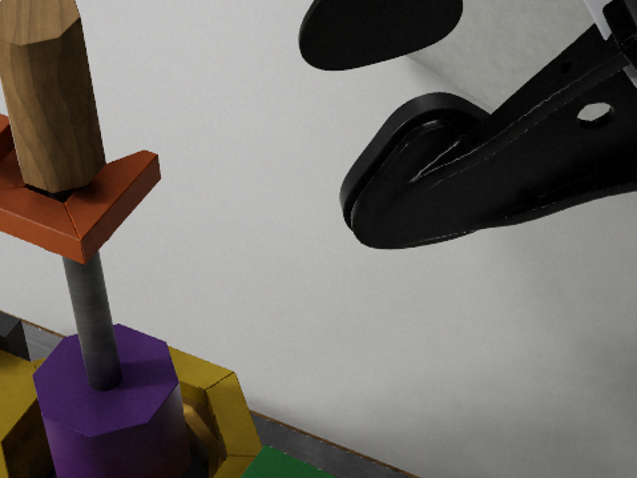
The point at <246, 281> appears at a camera distance of 61.9 centimetres.
The point at <416, 155> appears at a camera distance of 41.7 centimetres.
The point at <615, 132> appears at a camera distance of 41.3 centimetres.
The point at <146, 72> appears at a camera distance of 70.6 centimetres.
